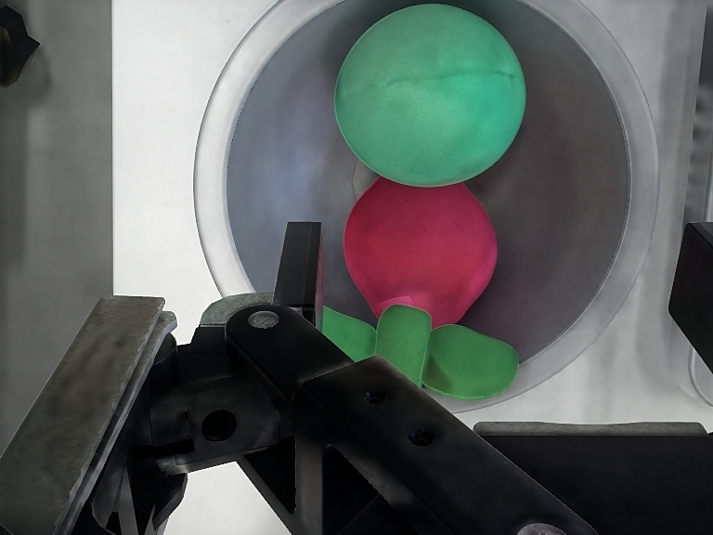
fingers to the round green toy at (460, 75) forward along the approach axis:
10.2 centimetres
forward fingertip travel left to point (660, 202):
10.6 centimetres
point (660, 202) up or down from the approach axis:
down
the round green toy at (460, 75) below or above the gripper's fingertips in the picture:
above
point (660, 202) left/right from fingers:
8.0 centimetres right
